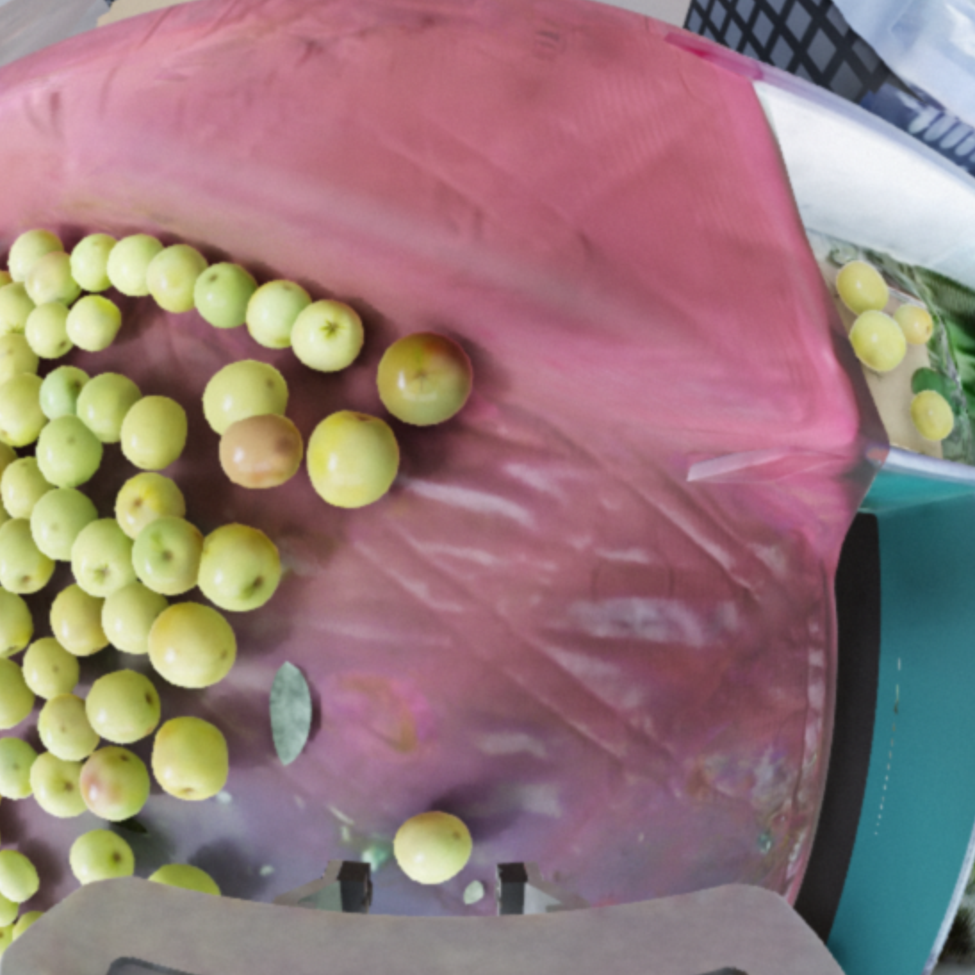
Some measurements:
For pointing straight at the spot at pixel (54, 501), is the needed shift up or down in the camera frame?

up

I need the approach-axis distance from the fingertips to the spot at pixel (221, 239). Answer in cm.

1.4 cm

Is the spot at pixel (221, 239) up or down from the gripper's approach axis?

up

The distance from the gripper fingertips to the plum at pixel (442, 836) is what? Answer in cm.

2.8 cm

